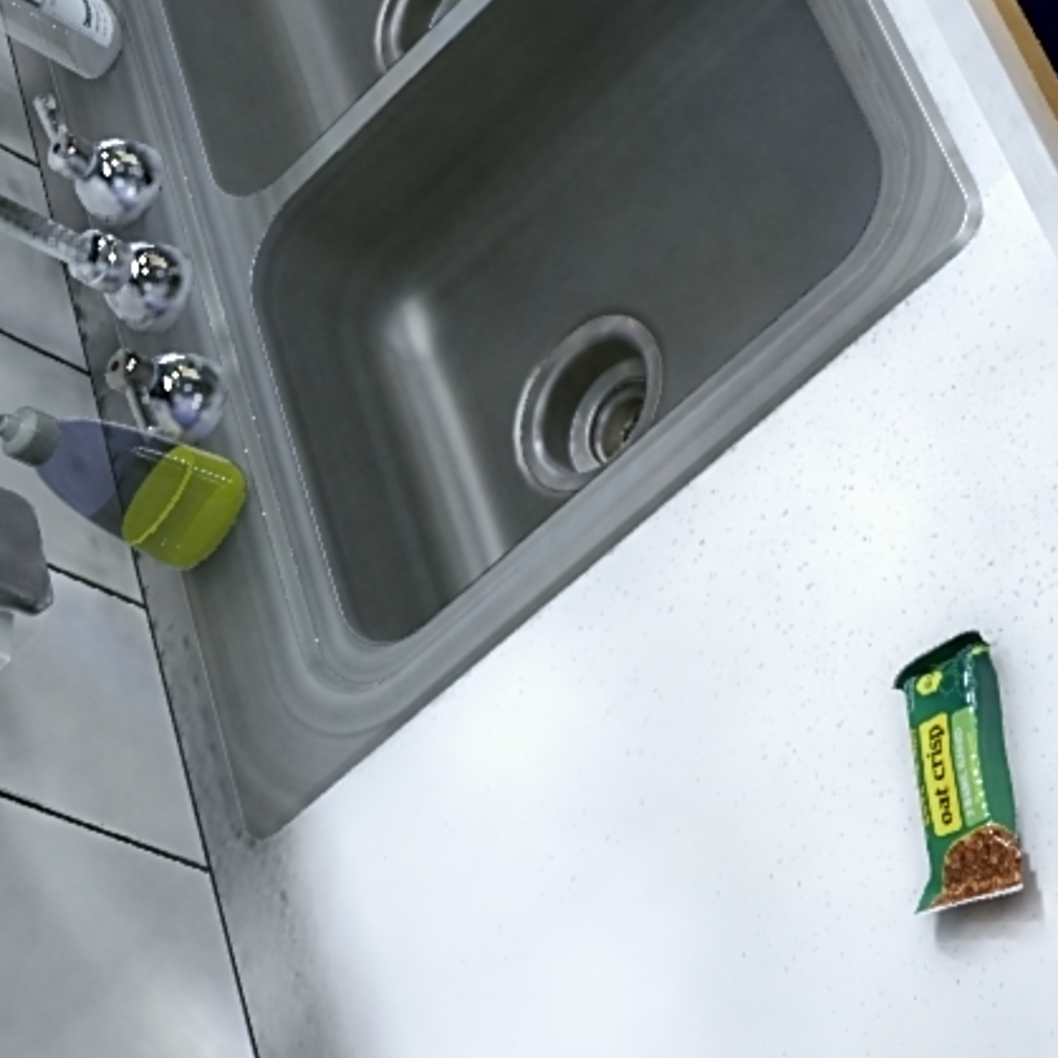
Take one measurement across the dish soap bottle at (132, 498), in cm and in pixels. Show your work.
Actual size ~ 6.6 cm
Opposite edges: (113, 535), (164, 437)
Size in pixels = sqrt((164 - 113)**2 + (535 - 437)**2) = 110 px
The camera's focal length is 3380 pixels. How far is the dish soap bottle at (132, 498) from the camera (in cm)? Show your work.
Depth = focal length * actual size / size in pixels = 3380 * 6.6 / 110 = 202.8 cm
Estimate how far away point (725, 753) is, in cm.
167.2
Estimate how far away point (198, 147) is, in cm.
218.2
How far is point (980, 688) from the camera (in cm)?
154.6
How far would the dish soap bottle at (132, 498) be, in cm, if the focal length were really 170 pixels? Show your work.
Depth = focal length * actual size / size in pixels = 170 * 6.6 / 110 = 10.2 cm
